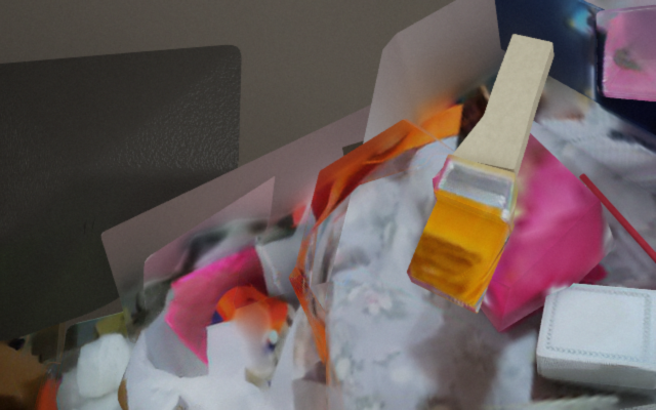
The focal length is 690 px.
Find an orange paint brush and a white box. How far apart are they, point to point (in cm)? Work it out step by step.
Orange paint brush: pixel (478, 182), depth ≈ 34.1 cm
White box: pixel (598, 323), depth ≈ 35.8 cm
Difference in the image plane ≈ 9.8 cm
Depth difference = 35.8 - 34.1 = 1.7 cm
Distance = √(difference in the image plane² + depth difference²) = √(9.8² + 1.7²) = 9.9 cm
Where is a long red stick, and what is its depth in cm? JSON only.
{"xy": [609, 206], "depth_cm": 42.5}
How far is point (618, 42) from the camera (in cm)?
32.2
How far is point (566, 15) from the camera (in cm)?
37.4
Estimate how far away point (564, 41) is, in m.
0.390
